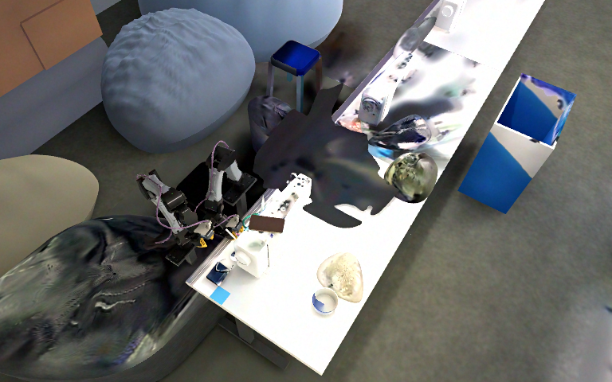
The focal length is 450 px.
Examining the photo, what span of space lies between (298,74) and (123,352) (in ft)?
7.63

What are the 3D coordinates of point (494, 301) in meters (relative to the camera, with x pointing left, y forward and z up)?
(-1.226, 2.899, -0.718)

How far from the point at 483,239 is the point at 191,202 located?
203.0 cm

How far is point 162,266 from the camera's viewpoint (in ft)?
7.44

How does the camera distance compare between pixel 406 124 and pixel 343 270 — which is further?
pixel 406 124

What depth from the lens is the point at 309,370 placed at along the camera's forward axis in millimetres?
2601

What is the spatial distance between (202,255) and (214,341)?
24.92 inches

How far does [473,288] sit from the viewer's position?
2.95 metres

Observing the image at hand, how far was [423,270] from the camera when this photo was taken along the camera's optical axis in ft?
9.86

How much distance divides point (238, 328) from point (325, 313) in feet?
2.45

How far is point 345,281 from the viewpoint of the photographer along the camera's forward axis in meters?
2.09

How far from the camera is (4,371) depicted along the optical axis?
208.6 cm

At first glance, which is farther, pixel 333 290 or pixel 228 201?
pixel 228 201

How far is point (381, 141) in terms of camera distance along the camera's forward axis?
2630 millimetres

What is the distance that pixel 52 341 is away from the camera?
2083 mm

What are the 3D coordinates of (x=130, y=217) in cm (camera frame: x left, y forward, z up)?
(100.0, 253.8, -15.2)
